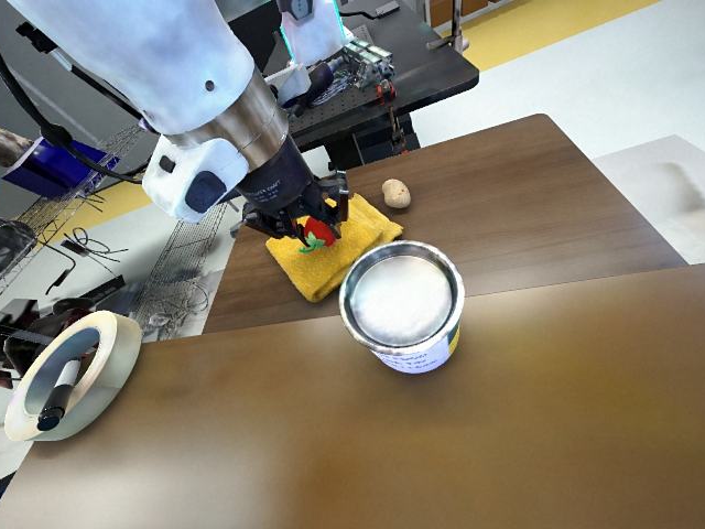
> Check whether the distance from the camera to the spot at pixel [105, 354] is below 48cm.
yes
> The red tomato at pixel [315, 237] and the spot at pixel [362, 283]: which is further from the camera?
red tomato at pixel [315, 237]
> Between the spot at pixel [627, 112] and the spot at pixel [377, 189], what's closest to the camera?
spot at pixel [377, 189]
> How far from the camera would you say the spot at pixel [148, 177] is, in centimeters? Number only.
20.3
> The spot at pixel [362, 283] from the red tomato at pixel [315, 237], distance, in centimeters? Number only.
21.6
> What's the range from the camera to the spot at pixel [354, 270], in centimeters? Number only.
14.9
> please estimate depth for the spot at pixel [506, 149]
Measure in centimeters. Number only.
41.5
